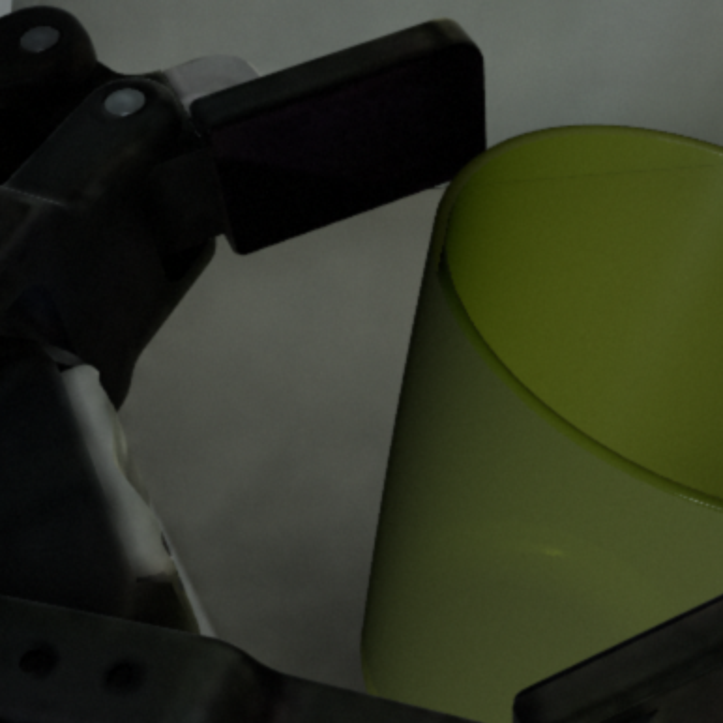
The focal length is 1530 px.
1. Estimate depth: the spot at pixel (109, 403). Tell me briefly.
Looks like 0.166 meters.
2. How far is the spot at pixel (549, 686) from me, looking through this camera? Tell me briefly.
That's 0.136 meters.
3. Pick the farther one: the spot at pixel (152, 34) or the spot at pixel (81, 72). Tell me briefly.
The spot at pixel (152, 34) is the farther one.
